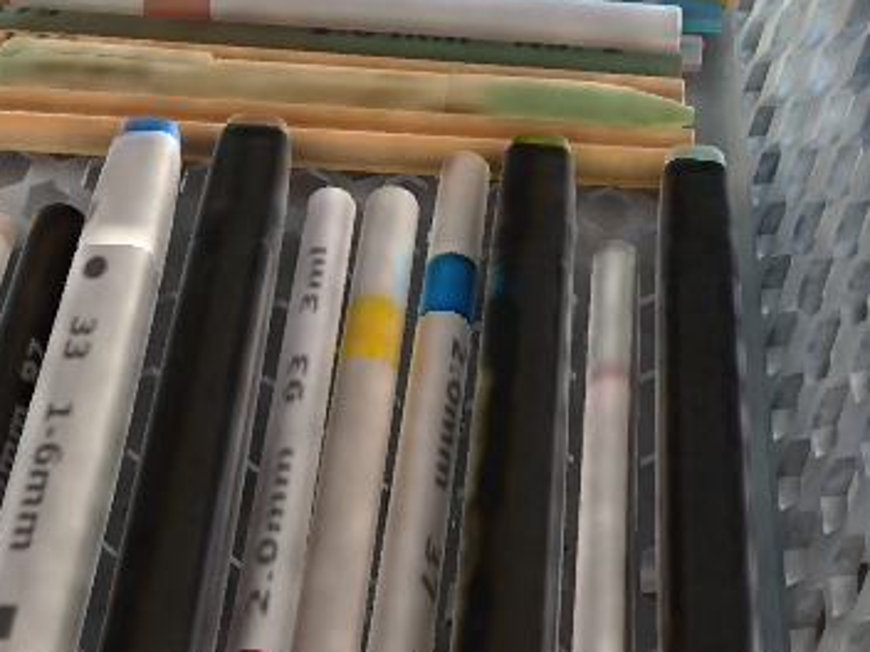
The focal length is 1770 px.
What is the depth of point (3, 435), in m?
0.265
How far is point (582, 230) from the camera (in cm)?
31.6
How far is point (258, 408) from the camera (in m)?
0.286
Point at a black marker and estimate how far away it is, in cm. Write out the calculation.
Position in the image: (512, 369)
Edges: (460, 547), (562, 556)
Size in pixels = sqrt((562 - 460)^2 + (556 - 547)^2) = 102 px
Real size ≈ 1.4 cm
Depth = focal length * real size / size in pixels = 1770 * 1.4 / 102 = 24.3 cm
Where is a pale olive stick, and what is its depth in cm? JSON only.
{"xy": [317, 85], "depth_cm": 33.4}
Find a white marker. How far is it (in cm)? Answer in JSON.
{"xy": [109, 307], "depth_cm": 28.0}
